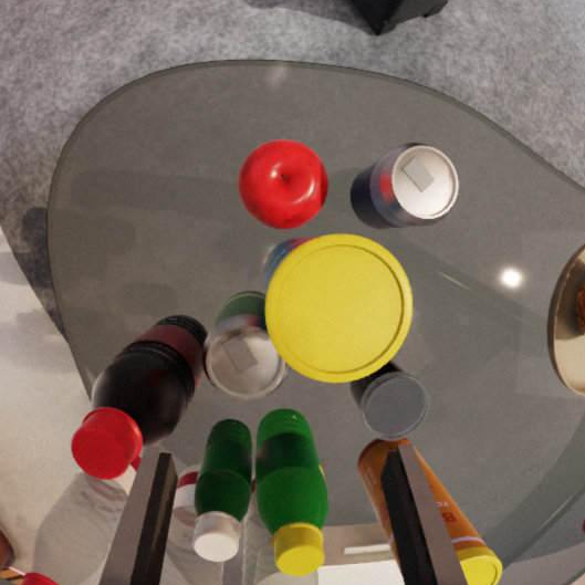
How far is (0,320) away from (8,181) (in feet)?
1.009

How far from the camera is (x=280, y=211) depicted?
0.299m

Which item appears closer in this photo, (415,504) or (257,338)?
(415,504)

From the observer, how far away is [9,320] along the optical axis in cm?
72.8

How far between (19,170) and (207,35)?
1.606 ft

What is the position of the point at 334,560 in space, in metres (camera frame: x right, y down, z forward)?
(0.046, 0.272, 0.345)

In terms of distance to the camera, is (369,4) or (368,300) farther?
(369,4)

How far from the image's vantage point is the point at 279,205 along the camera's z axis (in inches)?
11.66

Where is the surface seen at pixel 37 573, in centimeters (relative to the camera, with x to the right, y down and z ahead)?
(-16.2, 19.1, 18.1)

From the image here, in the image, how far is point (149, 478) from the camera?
8.7cm

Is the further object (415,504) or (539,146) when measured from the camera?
(539,146)

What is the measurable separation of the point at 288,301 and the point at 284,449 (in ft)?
0.566

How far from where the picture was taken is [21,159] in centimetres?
68.0

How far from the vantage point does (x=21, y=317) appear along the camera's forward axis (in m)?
0.730

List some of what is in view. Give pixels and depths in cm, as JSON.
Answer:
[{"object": "small green bottle", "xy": [232, 451], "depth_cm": 31.7}, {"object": "tea caddy", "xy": [354, 299], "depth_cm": 17.8}]

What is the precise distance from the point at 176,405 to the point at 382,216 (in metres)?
0.199

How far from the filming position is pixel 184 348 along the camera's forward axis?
27.4 cm

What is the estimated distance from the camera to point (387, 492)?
3.79 inches
